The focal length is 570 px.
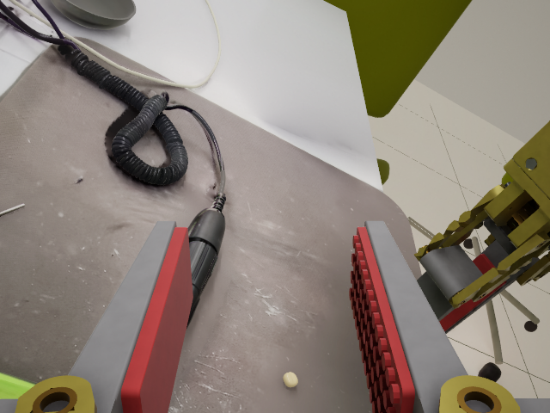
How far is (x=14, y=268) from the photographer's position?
1.085 ft

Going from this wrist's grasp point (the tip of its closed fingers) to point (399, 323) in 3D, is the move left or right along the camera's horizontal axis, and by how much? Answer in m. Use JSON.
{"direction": "right", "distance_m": 0.024}

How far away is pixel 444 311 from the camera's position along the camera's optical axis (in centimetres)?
30.3

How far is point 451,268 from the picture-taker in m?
0.281

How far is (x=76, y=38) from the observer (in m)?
0.527

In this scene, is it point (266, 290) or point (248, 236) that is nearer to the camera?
point (266, 290)

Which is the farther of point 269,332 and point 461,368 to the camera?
point 269,332

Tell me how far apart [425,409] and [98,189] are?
0.359m

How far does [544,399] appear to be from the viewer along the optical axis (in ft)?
0.285

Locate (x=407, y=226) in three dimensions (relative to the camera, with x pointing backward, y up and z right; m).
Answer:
(-0.614, -0.022, 0.143)

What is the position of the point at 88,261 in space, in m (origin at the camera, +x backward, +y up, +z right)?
(-0.362, -0.035, -0.118)

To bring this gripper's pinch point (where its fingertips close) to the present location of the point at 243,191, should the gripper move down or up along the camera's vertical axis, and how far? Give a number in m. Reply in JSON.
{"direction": "up", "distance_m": 0.028}

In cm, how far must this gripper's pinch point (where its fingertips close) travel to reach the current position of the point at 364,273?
2.9

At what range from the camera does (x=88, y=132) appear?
44.7 centimetres

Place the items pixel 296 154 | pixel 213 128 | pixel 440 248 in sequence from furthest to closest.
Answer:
pixel 296 154 > pixel 213 128 > pixel 440 248

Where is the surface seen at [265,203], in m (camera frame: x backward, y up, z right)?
(-0.505, 0.003, -0.009)

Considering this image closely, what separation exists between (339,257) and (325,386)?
0.460 feet

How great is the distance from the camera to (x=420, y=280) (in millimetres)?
312

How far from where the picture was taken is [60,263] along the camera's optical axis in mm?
349

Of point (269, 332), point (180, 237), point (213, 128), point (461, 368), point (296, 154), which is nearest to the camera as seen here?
point (461, 368)

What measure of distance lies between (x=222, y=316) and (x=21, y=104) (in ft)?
0.719

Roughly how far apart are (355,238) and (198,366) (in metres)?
0.241

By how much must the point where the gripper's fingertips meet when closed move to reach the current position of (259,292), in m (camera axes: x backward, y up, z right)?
(-0.280, -0.049, -0.011)

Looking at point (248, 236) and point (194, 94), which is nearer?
point (248, 236)

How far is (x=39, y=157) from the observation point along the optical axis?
40.1 cm

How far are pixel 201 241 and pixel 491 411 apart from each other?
318 millimetres

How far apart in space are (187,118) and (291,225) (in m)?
0.142
